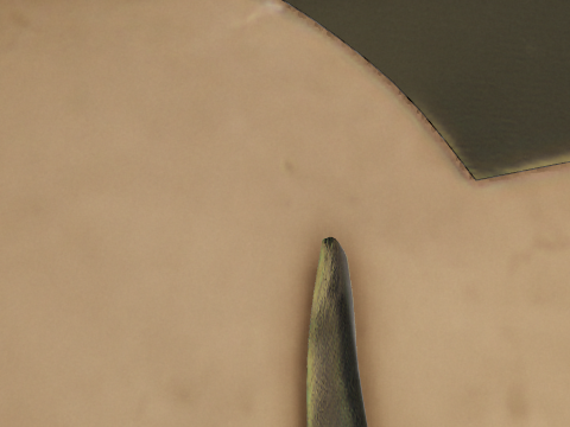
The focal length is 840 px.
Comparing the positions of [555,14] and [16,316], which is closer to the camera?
[16,316]

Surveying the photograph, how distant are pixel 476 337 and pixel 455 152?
58 millimetres

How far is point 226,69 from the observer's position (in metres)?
0.28

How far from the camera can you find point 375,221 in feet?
0.85

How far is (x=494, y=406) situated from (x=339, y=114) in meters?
0.10

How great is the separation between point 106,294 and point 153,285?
15 millimetres

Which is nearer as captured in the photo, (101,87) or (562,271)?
(562,271)

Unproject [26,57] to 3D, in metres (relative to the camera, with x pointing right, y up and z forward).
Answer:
(-0.086, 0.052, 0.282)

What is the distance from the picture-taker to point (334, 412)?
229 mm

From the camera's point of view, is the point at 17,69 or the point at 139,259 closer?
the point at 139,259

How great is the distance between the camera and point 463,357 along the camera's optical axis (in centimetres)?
24.5

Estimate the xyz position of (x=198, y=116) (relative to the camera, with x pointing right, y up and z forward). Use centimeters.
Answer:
(-2.8, 3.1, 27.2)

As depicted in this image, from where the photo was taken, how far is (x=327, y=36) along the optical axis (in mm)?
280

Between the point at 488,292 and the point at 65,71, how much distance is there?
0.15m

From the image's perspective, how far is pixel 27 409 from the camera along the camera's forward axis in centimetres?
24.5

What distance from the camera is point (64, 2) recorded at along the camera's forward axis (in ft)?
0.94

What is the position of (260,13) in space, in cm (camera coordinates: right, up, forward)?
(-0.8, 6.7, 28.3)

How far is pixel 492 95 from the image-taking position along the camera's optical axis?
0.881 ft

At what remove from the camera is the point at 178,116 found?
27.2 cm

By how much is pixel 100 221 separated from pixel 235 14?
8.3cm

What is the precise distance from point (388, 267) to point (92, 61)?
0.392 ft
